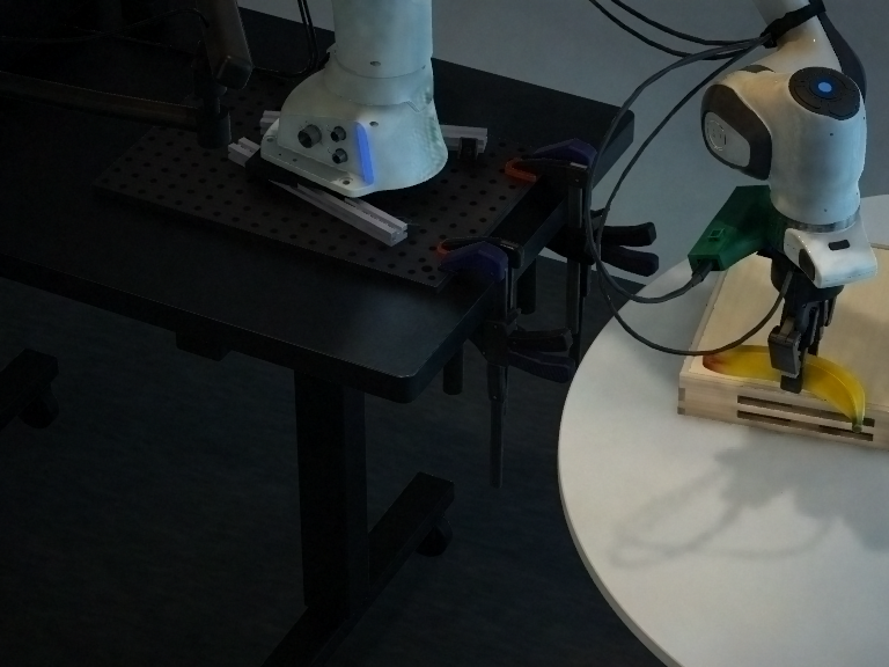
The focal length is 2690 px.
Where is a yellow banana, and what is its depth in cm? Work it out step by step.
Position in the image: (847, 388)
Edges: (827, 400), (849, 374)
Size in pixels = sqrt((849 - 827)^2 + (400 - 374)^2) = 34 px
True size: about 3.6 cm
Distance = focal length * true size / size in pixels = 2690 * 3.6 / 34 = 284.8 cm
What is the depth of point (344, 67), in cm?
303.7
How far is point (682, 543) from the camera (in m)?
2.737
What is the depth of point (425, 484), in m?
3.790
